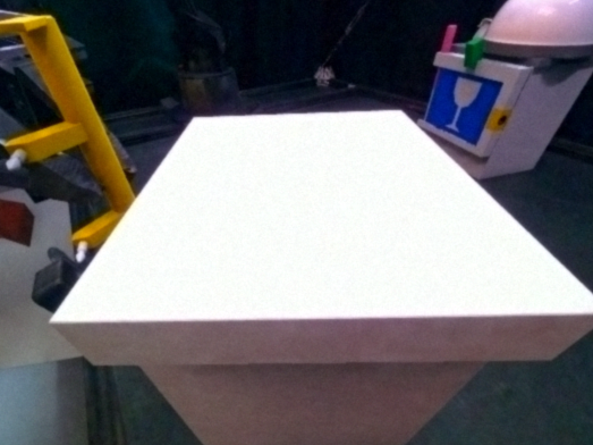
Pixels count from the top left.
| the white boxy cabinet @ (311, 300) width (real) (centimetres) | 16 |
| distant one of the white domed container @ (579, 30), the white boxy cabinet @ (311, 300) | white domed container |
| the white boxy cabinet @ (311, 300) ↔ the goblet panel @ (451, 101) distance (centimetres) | 51 |
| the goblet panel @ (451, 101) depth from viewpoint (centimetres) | 43 |
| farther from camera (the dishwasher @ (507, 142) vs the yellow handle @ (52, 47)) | dishwasher |
